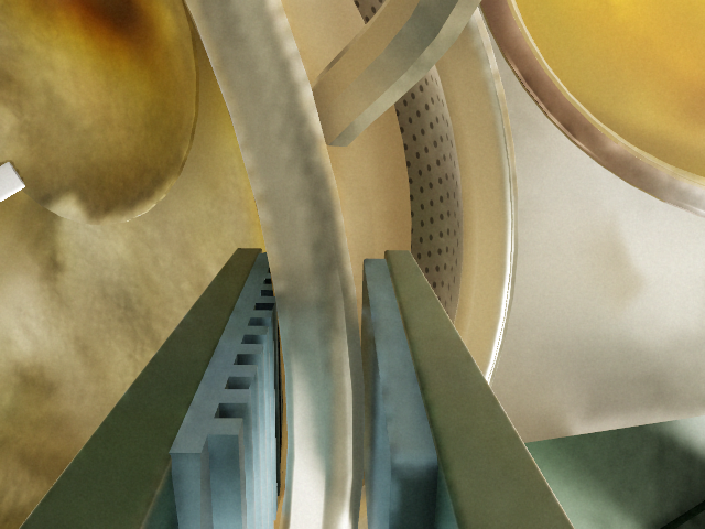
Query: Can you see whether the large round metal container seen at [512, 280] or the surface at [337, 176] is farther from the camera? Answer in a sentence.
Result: The more distant is the large round metal container seen at [512, 280].
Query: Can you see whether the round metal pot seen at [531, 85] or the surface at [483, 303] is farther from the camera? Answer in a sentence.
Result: The more distant is the round metal pot seen at [531, 85].
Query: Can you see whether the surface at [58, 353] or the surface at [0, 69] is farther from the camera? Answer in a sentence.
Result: The more distant is the surface at [58, 353].
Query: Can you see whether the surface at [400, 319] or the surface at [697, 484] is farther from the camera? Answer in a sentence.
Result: The more distant is the surface at [697, 484].
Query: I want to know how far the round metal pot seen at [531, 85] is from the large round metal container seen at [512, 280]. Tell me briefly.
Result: approx 53 mm
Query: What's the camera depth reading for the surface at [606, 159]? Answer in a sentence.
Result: The depth is 143 mm.
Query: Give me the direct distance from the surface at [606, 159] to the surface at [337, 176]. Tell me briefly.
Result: 92 mm
